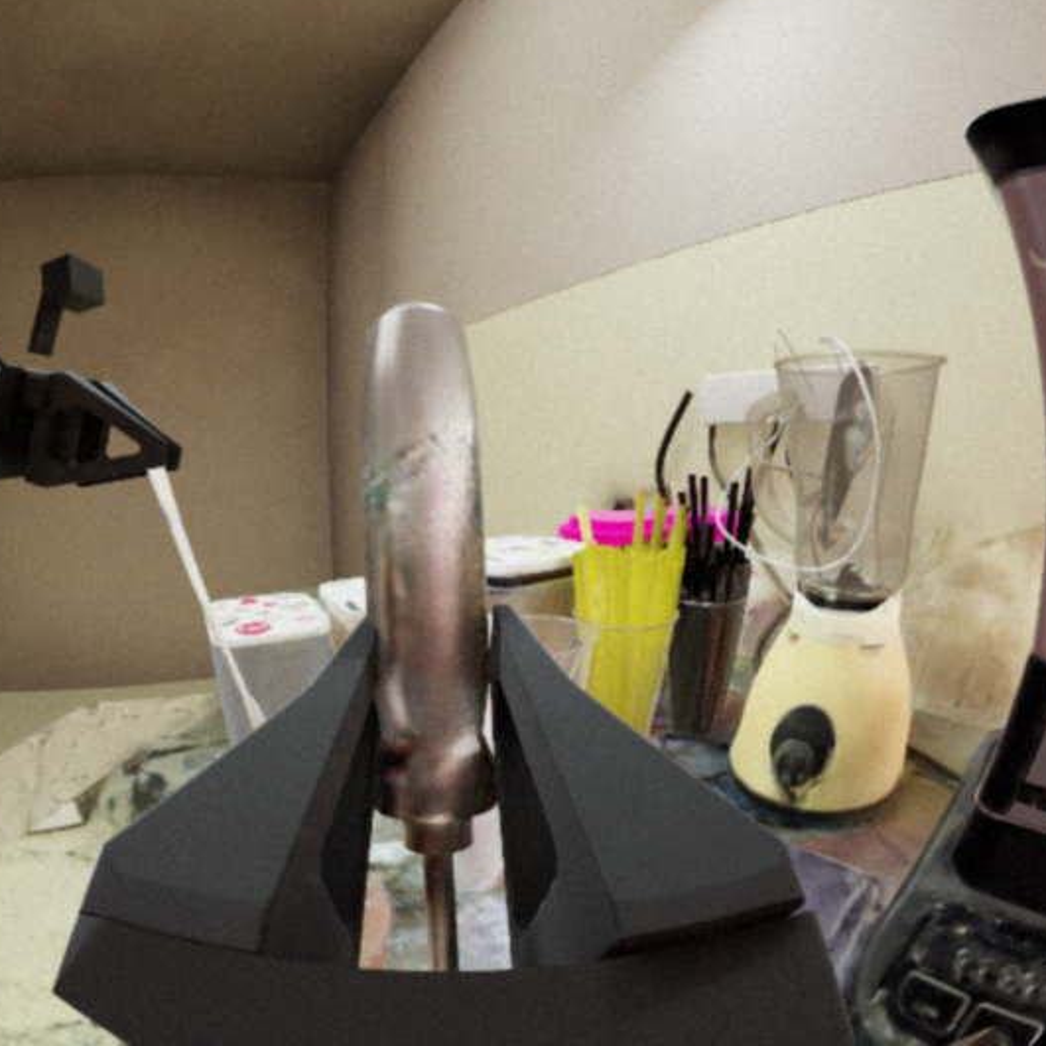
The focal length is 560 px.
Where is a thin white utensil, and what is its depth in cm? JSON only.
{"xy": [166, 495], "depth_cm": 29.8}
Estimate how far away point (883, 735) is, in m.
0.315
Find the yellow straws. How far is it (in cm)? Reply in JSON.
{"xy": [609, 593], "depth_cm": 44.5}
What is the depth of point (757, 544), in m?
0.761
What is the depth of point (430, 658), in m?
0.095
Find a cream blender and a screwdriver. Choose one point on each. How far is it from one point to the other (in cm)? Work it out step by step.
Cream blender: at (830, 656), depth ≈ 35.3 cm
Screwdriver: at (412, 444), depth ≈ 10.6 cm
Difference in the image plane ≈ 34.1 cm
Depth difference = 35.3 - 10.6 = 24.7 cm
Distance = √(difference in the image plane² + depth difference²) = √(34.1² + 24.7²) = 42.1 cm
